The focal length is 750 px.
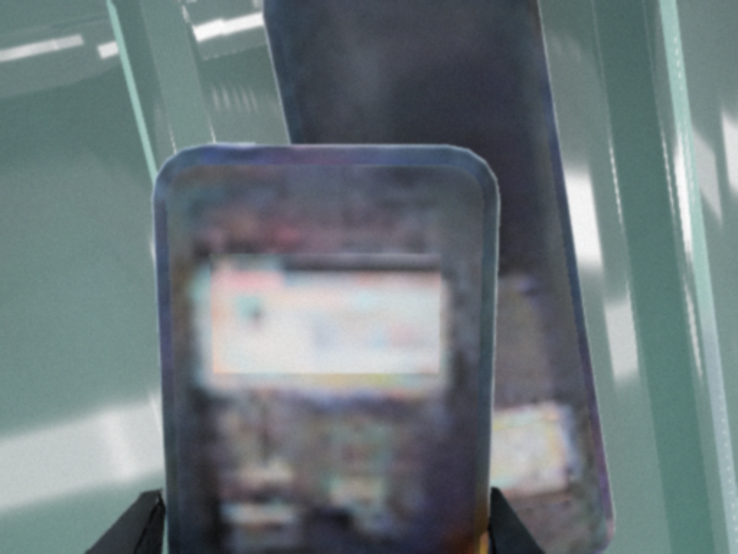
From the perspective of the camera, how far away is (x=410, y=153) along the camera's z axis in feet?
0.32

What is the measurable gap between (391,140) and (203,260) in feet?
0.15

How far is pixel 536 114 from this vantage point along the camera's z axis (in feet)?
0.41

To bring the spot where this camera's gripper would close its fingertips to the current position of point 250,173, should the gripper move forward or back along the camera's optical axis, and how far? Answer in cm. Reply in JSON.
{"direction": "back", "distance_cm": 1.7}

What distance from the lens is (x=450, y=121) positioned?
12.8 centimetres

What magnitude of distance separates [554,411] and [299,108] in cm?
7.0

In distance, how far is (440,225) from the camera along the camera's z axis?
98mm

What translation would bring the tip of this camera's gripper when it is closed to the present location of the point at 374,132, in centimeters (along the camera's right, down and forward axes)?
(0.7, -5.5, 1.5)

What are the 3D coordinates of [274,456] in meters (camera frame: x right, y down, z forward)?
(-0.013, 0.024, 0.103)

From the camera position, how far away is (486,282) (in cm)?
9.9

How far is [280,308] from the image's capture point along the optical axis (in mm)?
99

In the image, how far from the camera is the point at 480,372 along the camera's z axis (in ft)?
0.33

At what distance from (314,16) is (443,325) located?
58 mm

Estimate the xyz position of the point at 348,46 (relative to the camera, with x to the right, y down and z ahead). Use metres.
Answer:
(-0.003, -0.038, 0.126)

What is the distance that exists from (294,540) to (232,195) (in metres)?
0.05

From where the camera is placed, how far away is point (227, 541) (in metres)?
0.10

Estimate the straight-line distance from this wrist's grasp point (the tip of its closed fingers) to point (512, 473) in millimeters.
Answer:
41

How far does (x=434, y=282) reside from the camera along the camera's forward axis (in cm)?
9.8

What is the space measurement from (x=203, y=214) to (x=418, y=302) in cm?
3.0

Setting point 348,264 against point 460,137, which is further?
point 460,137

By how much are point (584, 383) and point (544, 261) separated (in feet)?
0.08

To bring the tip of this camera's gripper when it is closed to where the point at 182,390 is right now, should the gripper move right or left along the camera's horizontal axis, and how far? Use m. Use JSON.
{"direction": "left", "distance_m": 0.019}

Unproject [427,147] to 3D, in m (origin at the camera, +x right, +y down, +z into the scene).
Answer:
(0.008, -0.017, 0.097)

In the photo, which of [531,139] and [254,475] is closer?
[254,475]

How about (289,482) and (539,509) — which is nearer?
(289,482)
